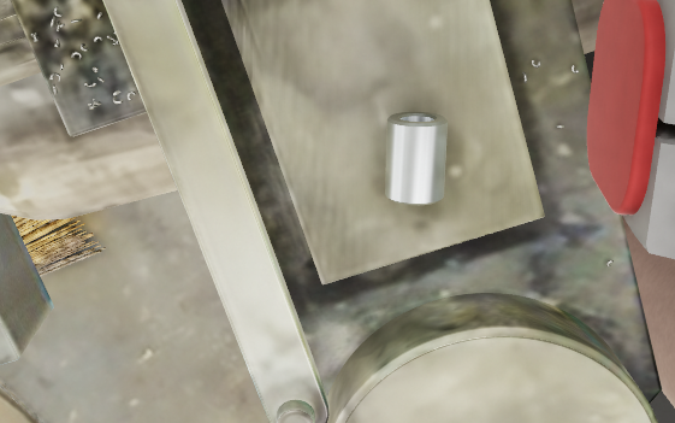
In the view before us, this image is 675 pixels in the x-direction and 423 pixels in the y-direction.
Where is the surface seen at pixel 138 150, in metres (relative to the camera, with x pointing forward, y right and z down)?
(0.379, -0.091, -0.028)

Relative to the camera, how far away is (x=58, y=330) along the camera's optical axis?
1.178 meters

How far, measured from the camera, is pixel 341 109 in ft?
0.718

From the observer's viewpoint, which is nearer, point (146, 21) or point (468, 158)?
point (146, 21)

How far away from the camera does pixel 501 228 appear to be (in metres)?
0.231

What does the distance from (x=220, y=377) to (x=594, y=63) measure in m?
1.124

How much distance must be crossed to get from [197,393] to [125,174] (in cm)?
88.1

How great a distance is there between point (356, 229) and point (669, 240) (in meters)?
0.123

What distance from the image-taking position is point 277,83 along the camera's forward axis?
21.6 centimetres

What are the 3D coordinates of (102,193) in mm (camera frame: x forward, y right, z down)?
(395, -112, -9)

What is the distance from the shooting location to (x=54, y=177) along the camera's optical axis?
1.261 feet

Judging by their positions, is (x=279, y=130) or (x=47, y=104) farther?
(x=47, y=104)

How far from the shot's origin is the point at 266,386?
22.1 centimetres

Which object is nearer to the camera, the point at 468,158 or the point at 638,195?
the point at 638,195

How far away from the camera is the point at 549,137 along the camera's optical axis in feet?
0.783

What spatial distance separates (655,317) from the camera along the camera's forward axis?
66.0cm

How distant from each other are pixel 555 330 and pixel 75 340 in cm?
105.6
